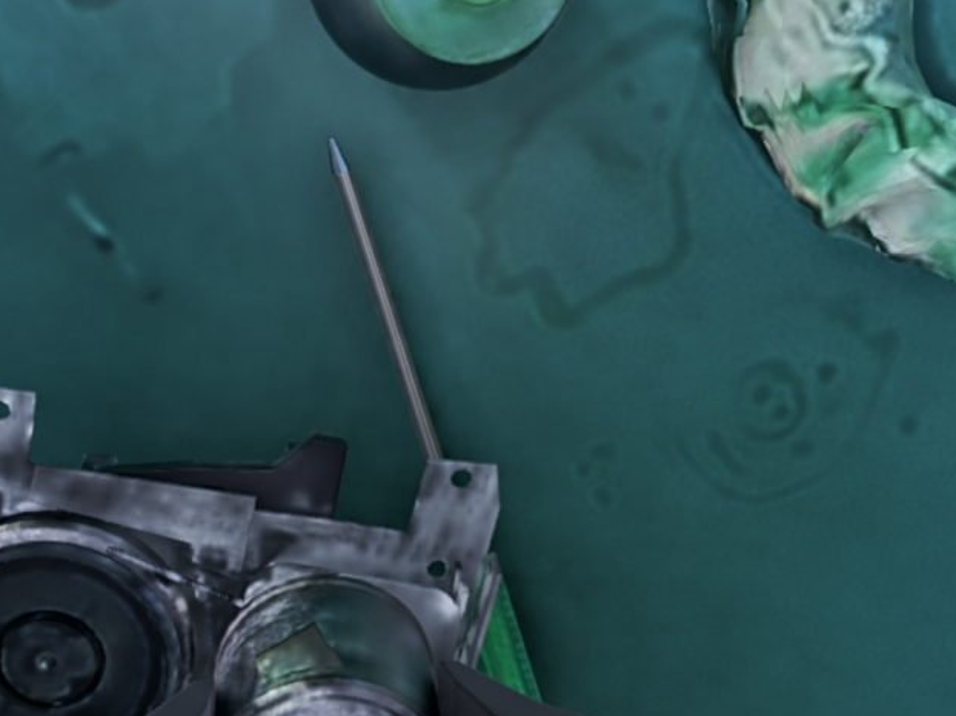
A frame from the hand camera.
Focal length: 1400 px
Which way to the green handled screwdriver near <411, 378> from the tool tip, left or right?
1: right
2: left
1: right
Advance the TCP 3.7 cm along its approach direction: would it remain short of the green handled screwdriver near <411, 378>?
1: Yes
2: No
1: Yes
